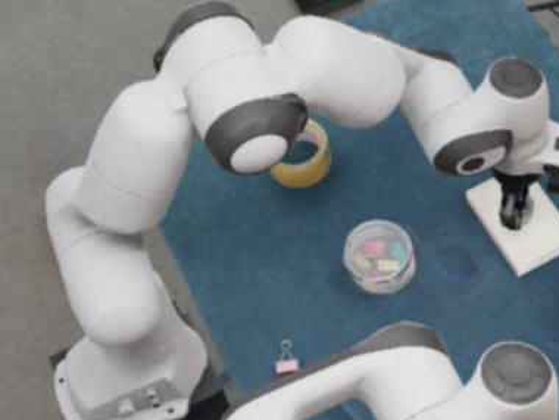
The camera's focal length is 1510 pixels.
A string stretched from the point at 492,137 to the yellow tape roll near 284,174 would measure 0.47m.
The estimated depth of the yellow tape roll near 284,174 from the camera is 2.34m.
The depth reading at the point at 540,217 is 2.24m.
